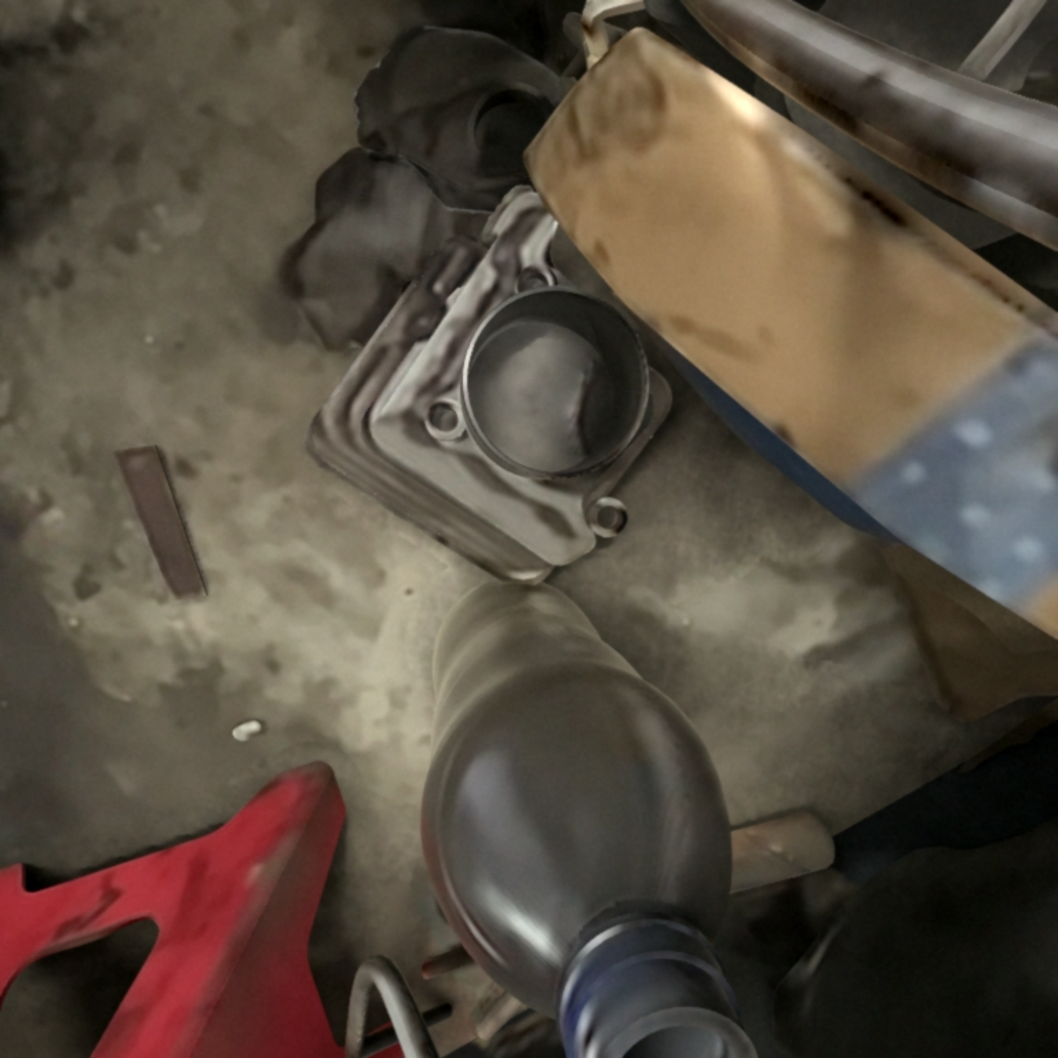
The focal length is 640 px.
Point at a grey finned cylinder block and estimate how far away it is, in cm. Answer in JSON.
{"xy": [480, 458], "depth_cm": 29.1}
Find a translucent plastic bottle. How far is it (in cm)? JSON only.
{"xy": [561, 740], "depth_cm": 15.0}
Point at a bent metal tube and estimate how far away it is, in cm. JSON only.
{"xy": [970, 119], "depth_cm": 11.0}
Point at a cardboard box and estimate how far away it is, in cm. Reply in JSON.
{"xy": [967, 489], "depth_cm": 19.4}
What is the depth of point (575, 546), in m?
0.30
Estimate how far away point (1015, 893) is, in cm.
27.6
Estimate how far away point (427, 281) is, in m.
0.29
